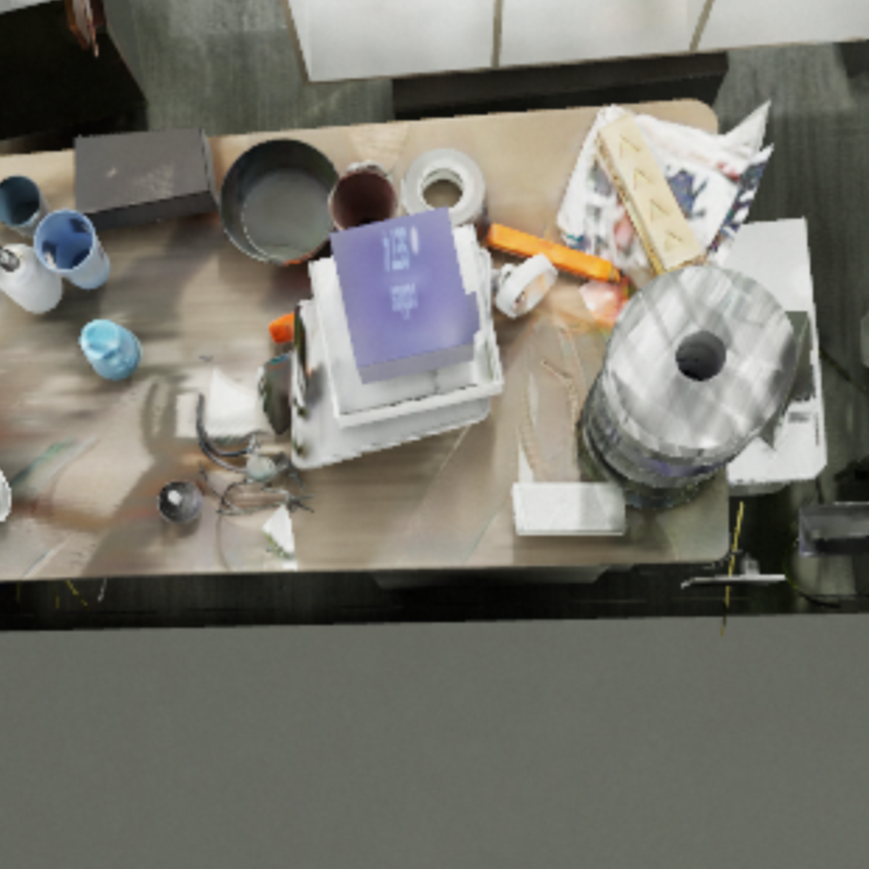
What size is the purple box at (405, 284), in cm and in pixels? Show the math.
Real size ≈ 18.9 cm
Edges: (390, 219), (425, 369)
Size in pixels = √((425 - 390)² + (369 - 219)²) = 154 px
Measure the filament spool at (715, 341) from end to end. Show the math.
Real size ≈ 21.0 cm
Edges: (626, 431), (767, 290)
Size in pixels = √((767 - 626)² + (431 - 290)²) = 199 px
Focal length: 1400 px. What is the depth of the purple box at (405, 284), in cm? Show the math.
Distance = focal length × real size / size in pixels = 1400 × 18.9 / 154 = 171.8 cm
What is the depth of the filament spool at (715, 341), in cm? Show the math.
Distance = focal length × real size / size in pixels = 1400 × 21.0 / 199 = 147.7 cm
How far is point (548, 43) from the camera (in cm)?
218.7
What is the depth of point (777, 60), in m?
2.67
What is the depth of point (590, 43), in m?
2.18
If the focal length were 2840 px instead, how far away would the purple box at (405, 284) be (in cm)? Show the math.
Distance = focal length × real size / size in pixels = 2840 × 18.9 / 154 = 348.5 cm
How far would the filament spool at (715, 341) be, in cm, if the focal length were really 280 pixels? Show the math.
Distance = focal length × real size / size in pixels = 280 × 21.0 / 199 = 29.5 cm
